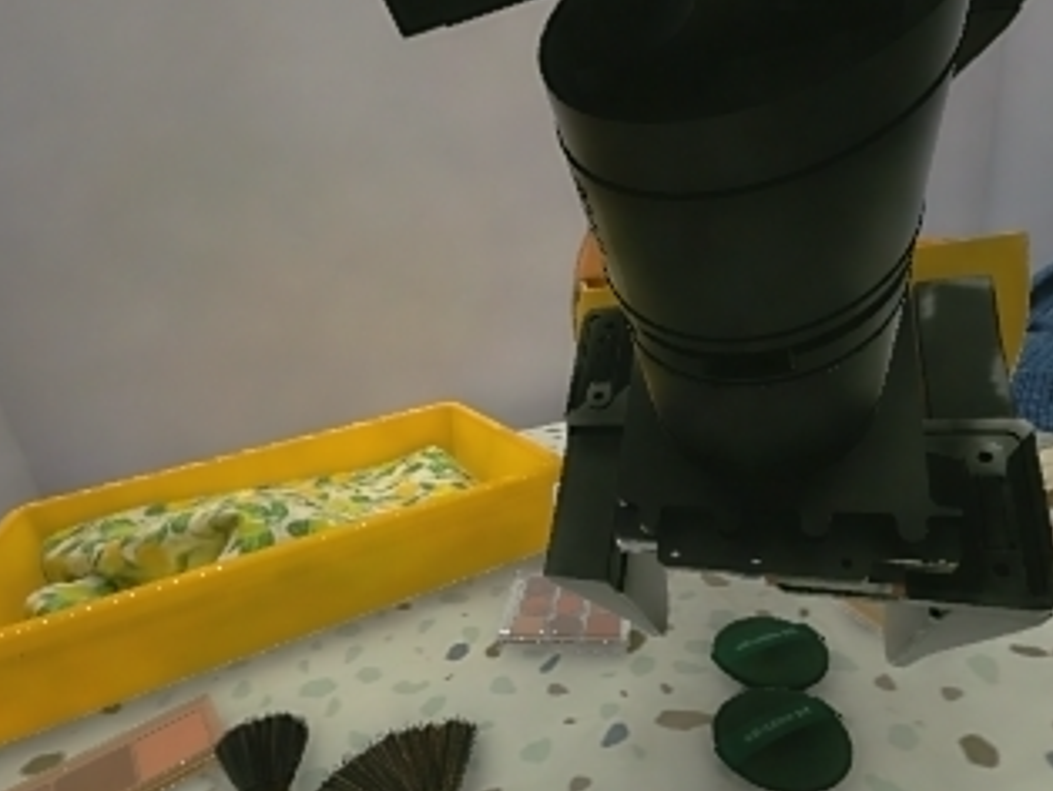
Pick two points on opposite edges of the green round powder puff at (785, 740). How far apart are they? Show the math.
Real span: about 5.2 cm
Opposite edges: (714, 740), (851, 740)
Span in the image = 851 - 714 = 137 px
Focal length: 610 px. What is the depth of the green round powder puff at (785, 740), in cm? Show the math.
Depth = focal length * real span / span in the image = 610 * 5.2 / 137 = 23.2 cm
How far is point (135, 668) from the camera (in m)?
0.330
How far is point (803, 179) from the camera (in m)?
0.079
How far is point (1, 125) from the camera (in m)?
0.536
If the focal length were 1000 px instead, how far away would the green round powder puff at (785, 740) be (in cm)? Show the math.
Depth = focal length * real span / span in the image = 1000 * 5.2 / 137 = 38.0 cm
